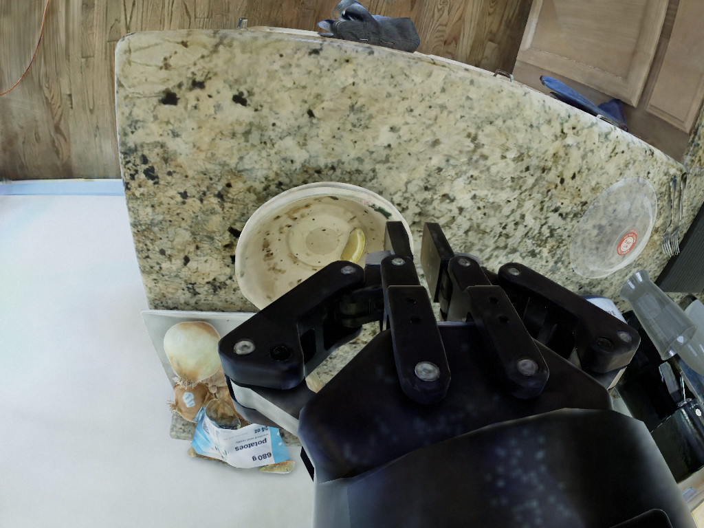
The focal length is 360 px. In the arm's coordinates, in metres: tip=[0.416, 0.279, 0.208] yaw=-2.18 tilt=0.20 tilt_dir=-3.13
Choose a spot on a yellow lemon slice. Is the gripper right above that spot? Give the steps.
Yellow lemon slice: pixel (357, 247)
Going straight down, the gripper lands at: (350, 110)
Gap right in the image ≈ 0.008 m
Gap up in the image ≈ -0.162 m
Image right, in the arm's axes = (cos(yaw), sin(yaw)) = (cos(-2.18), sin(-2.18)) = (-0.572, -0.820)
Image up, in the arm's axes = (-sin(yaw), cos(yaw)) = (0.820, -0.572)
Move = gap right × image right + gap up × image up = 0.008 × (-0.572, -0.820) + (-0.162) × (0.820, -0.572) = (-0.137, 0.086) m
Goal = tip + move = (0.416, 0.279) + (-0.137, 0.086) = (0.279, 0.365) m
Distance to move = √((-0.137)² + 0.086²) = 0.162 m
Lined up (within 0.02 m)? 0.162 ≥ 0.02, so no
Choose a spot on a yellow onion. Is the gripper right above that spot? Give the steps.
Yellow onion: pixel (190, 347)
Going straight down, the gripper lands at: (350, 110)
Gap right in the image ≈ -0.226 m
Gap up in the image ≈ -0.275 m
Image right, in the arm's axes = (cos(yaw), sin(yaw)) = (cos(-2.18), sin(-2.18)) = (-0.572, -0.820)
Image up, in the arm's axes = (-sin(yaw), cos(yaw)) = (0.820, -0.572)
Move = gap right × image right + gap up × image up = -0.226 × (-0.572, -0.820) + (-0.275) × (0.820, -0.572) = (-0.096, 0.343) m
Goal = tip + move = (0.416, 0.279) + (-0.096, 0.343) = (0.320, 0.622) m
Distance to move = √((-0.096)² + 0.343²) = 0.356 m
Lined up (within 0.02 m)? 0.356 ≥ 0.02, so no
